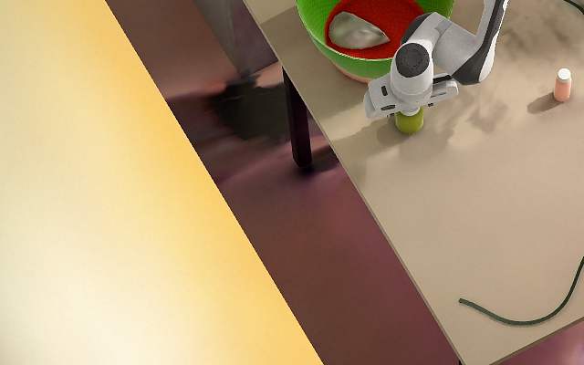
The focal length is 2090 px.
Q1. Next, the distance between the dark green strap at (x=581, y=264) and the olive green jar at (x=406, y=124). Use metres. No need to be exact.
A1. 0.5 meters

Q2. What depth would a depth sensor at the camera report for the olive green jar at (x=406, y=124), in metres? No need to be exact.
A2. 4.5 meters

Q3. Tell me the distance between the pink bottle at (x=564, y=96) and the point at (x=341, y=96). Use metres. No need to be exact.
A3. 0.5 meters

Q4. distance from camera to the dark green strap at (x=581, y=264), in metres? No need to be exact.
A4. 4.4 meters

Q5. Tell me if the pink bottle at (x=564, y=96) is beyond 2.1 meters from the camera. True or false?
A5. true

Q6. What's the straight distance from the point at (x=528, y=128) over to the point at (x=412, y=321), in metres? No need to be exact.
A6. 0.8 meters

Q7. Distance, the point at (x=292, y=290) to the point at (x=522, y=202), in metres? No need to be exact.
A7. 0.9 meters

